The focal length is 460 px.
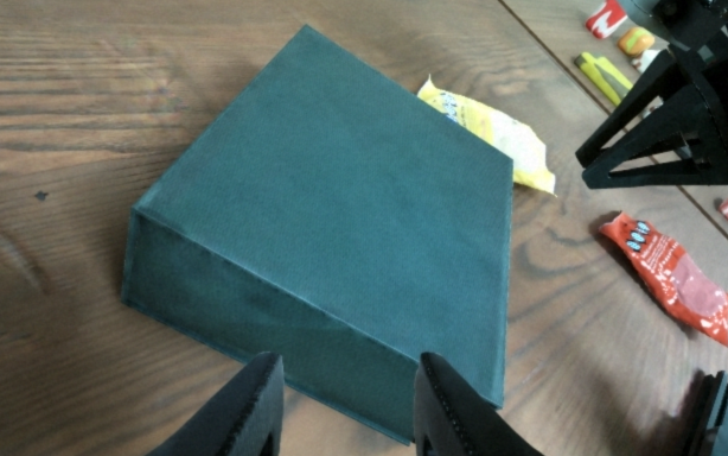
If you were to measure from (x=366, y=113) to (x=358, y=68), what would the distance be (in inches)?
1.84

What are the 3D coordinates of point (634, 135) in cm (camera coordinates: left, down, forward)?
(-16.6, -5.6, 28.0)

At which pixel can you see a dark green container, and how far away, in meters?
(336, 162), 0.252 meters

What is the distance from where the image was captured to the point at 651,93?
0.288m

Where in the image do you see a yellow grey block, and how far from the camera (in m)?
[612, 89], 0.796 m

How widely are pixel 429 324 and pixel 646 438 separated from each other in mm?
275

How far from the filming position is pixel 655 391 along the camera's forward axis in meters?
0.408

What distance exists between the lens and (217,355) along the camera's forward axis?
24.6 centimetres

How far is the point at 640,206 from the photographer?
62.4cm

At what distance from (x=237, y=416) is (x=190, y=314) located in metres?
0.183

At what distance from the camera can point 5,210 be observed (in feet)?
0.777

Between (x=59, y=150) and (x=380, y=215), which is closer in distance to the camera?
(x=380, y=215)

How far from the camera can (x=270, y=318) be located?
215mm

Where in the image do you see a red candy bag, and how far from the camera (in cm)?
(647, 246), 50.3 cm

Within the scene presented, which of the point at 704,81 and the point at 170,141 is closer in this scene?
the point at 704,81

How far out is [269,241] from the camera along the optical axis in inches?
7.93

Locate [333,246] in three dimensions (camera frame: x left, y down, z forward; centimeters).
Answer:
(1.4, 0.9, 21.7)

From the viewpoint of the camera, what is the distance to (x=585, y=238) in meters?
0.504

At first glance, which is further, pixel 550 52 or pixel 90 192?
pixel 550 52

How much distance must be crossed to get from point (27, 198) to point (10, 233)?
0.023m
